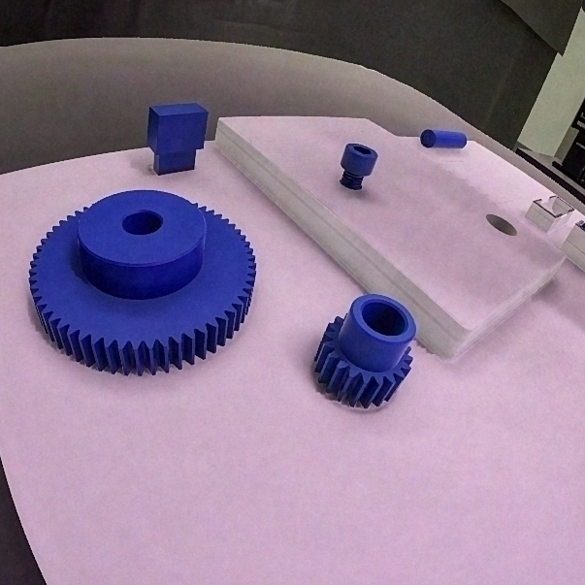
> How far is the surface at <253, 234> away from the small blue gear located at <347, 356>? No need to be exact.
about 6 centimeters
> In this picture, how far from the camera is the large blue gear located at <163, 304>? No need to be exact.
about 9 centimeters
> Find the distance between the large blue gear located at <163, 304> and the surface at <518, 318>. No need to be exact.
about 12 centimeters
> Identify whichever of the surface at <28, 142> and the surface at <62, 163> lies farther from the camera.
the surface at <28, 142>
